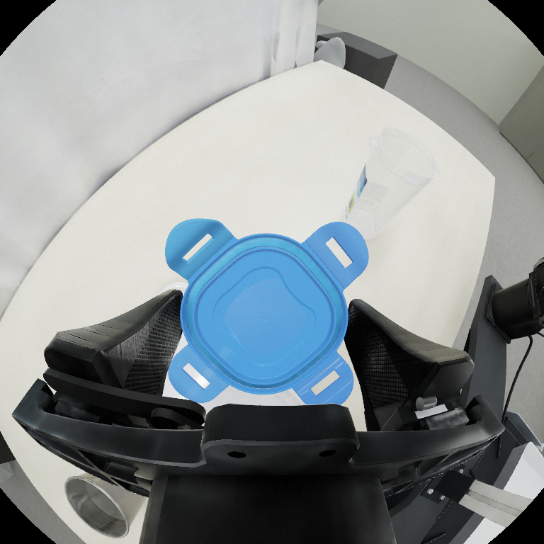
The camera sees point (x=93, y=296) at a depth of 0.307 metres.
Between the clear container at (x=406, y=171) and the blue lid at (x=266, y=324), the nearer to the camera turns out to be the blue lid.
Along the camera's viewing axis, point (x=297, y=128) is 0.433 metres out.
